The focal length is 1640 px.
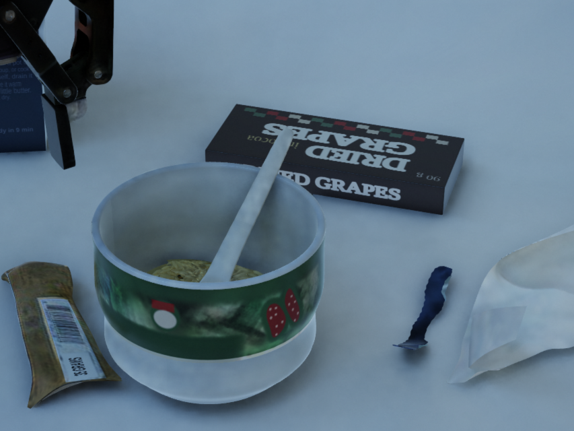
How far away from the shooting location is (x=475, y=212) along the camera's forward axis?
1018 millimetres

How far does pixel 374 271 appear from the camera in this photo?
96.1cm

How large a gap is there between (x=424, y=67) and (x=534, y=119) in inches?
4.10

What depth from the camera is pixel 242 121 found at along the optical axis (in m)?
1.07

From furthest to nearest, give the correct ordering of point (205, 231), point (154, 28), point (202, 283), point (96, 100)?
point (154, 28) > point (96, 100) > point (205, 231) > point (202, 283)

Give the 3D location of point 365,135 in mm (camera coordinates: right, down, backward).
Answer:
(50, -51, -1057)

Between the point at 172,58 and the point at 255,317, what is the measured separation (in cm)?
42.5

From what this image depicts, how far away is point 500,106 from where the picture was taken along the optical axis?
1.14 metres

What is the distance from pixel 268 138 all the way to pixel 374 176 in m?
0.08

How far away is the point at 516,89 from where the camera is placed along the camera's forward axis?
1.16 metres

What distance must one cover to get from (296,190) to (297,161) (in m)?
0.16

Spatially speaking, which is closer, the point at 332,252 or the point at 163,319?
the point at 163,319

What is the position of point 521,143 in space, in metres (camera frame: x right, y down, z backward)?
(0.156, -0.048, -1.093)

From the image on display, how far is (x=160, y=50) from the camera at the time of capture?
120.2 cm

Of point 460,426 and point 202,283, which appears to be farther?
point 460,426

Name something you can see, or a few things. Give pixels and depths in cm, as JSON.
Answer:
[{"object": "white plastic spoon", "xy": [226, 254], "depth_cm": 86.0}, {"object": "small dark blue strip", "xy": [439, 288], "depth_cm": 93.6}, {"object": "brown packet", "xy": [44, 293], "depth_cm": 90.7}]

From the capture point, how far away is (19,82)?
1.05 metres

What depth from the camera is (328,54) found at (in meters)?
1.20
